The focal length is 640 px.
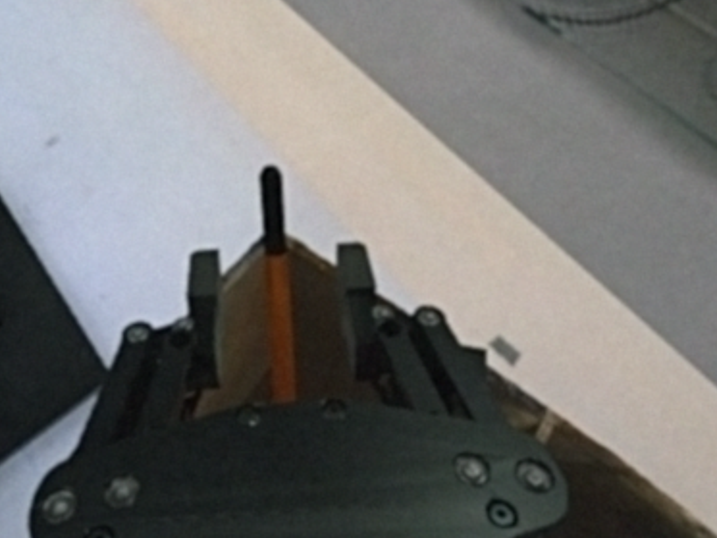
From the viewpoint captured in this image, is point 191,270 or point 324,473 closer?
point 324,473

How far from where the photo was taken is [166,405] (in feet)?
0.431

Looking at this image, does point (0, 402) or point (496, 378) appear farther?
point (0, 402)

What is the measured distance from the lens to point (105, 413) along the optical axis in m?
0.129

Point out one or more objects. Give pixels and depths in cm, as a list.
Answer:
- rod (270, 184): 18.1 cm

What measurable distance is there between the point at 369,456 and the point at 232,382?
0.563 ft

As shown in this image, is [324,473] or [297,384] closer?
[324,473]

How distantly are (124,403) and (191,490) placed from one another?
0.088ft

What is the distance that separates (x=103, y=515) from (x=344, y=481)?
0.133 feet

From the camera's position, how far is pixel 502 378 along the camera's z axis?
0.191 metres

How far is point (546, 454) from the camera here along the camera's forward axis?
0.415 feet

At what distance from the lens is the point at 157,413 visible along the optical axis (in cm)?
13.0

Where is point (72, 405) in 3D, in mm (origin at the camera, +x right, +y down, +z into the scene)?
(-146, 67, 318)

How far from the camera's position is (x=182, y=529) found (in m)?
0.110

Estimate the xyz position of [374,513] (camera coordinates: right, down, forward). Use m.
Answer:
(0.000, 0.038, 0.115)

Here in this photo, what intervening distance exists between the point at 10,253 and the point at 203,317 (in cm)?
24.6

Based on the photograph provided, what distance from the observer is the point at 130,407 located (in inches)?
5.79

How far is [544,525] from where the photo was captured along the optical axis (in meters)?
0.117
